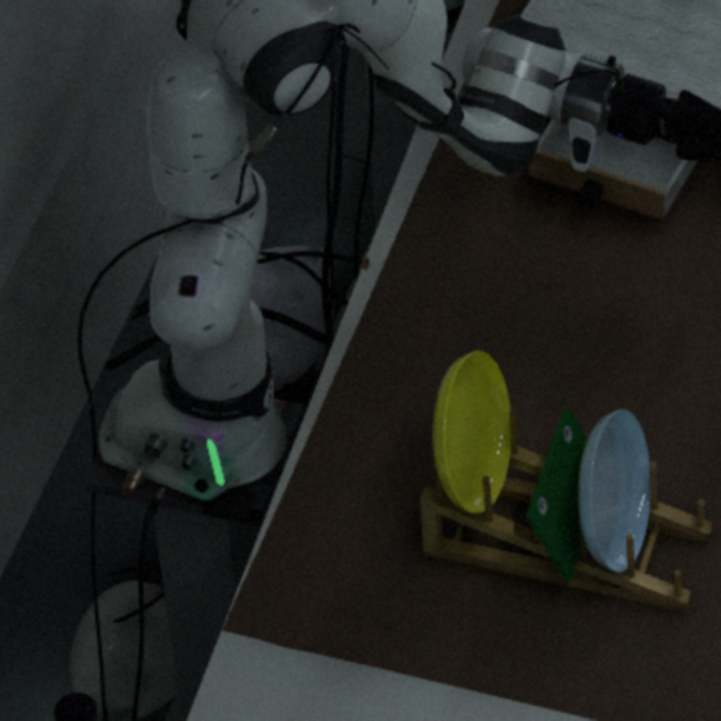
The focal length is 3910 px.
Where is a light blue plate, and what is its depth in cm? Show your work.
Pixel: (613, 464)
Edge pixels: (614, 410), (614, 572)
Size in the image = 572 − 410 = 162 px
Actual size ≈ 18.2 cm
Depth = focal length × actual size ÷ size in the image = 3910 × 18.2 ÷ 162 = 439.3 cm
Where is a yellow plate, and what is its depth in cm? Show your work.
Pixel: (483, 438)
Edge pixels: (471, 352), (471, 513)
Size in the image = 513 − 352 = 161 px
Actual size ≈ 18.1 cm
Depth = focal length × actual size ÷ size in the image = 3910 × 18.1 ÷ 161 = 439.6 cm
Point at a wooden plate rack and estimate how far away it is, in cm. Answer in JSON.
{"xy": [620, 583], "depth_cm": 443.4}
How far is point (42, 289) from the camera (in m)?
5.324
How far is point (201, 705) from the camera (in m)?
4.358
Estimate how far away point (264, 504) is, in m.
4.686
